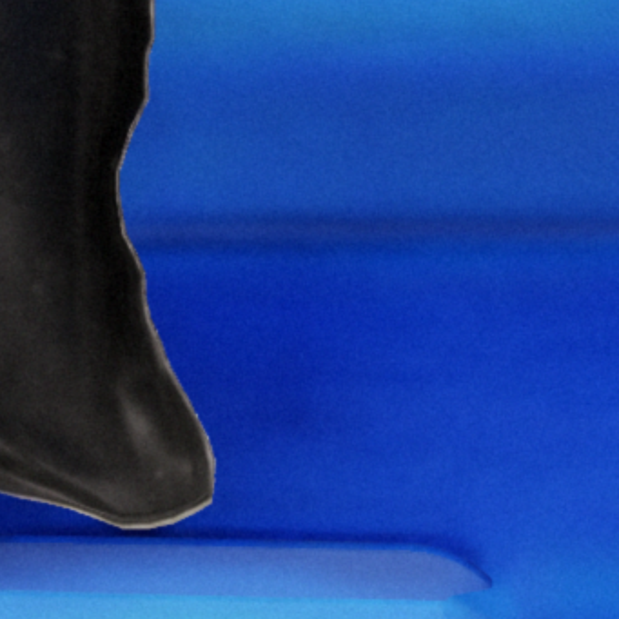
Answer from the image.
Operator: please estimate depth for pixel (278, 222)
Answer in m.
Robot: 0.237 metres.
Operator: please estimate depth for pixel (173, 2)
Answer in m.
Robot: 0.219 metres.
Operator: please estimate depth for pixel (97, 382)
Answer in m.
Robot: 0.161 metres.
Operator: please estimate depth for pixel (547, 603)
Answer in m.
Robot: 0.180 metres.
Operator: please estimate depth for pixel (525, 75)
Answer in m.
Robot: 0.215 metres.
